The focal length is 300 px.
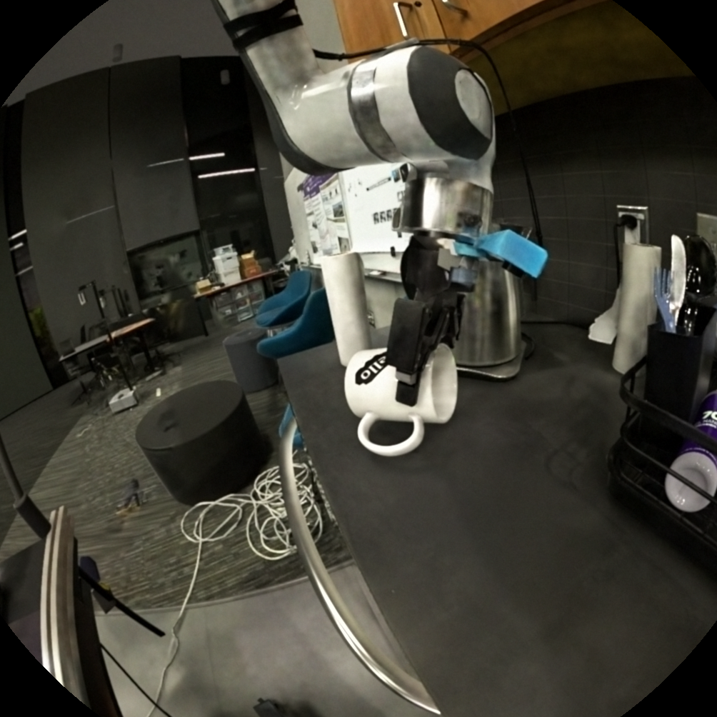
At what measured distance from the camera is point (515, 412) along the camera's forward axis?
1.152 ft

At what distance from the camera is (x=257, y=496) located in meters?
1.39

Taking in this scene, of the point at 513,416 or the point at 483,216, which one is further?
the point at 513,416

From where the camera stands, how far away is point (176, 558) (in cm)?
102.3

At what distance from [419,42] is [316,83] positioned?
109 millimetres

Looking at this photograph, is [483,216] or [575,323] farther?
[575,323]

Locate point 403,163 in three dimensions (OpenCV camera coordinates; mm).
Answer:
(198, -871, 1157)

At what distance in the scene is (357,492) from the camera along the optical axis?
0.944 feet

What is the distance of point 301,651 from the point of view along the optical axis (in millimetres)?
657

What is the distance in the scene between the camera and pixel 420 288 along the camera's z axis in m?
0.27

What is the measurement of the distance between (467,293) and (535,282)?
1.000ft

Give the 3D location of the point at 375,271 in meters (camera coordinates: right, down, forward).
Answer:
(0.106, -0.554, 1.867)

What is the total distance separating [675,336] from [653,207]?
39.1 cm

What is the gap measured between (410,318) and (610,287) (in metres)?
0.51

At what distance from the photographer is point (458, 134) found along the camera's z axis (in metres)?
0.16

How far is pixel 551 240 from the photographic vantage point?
0.55 metres

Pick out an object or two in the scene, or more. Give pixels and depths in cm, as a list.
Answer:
- white mug (363, 382): 32.9 cm
- black dish rack (651, 408): 13.0 cm
- pouf (219, 455): 133.5 cm
- white paper towel roll (351, 337): 54.1 cm

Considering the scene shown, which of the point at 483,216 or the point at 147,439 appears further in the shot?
the point at 147,439
